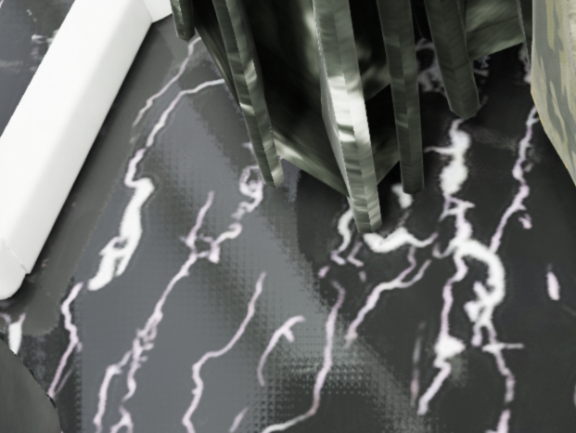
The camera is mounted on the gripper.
[request] Camera-to-pixel (x=344, y=323) range?
A: 0.377 m B: 1.363 m C: 0.717 m
[reply] A
[request] Give me the depth of pixel (x=75, y=356).
A: 2.029 m B: 0.694 m C: 0.406 m D: 1.187 m
[reply] C
[request] Which sits closer to the camera, pixel (x=134, y=160) or pixel (x=467, y=321), in this frame?
A: pixel (x=134, y=160) B: pixel (x=467, y=321)
[reply] B
[request] How far does the camera sit from pixel (x=447, y=225)?
A: 0.388 m B: 0.267 m C: 0.564 m
[reply] A
[request] Depth of pixel (x=552, y=216) from the viewer?
A: 1.405 m B: 0.376 m C: 0.195 m D: 0.727 m
[reply] B
